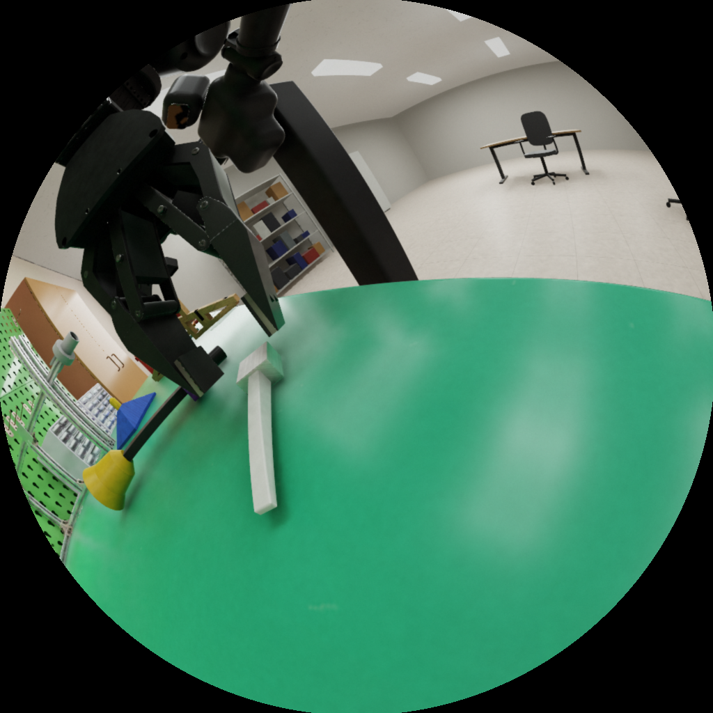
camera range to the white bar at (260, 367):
10 centimeters.
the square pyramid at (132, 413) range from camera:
28 centimeters.
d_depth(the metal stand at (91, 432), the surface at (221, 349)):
13 centimeters.
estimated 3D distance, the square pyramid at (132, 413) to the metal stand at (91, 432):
27 centimeters.
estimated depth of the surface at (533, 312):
6 centimeters.
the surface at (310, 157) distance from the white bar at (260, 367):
71 centimeters.
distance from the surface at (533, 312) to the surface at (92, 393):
150 centimeters.
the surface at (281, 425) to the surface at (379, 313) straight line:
6 centimeters.
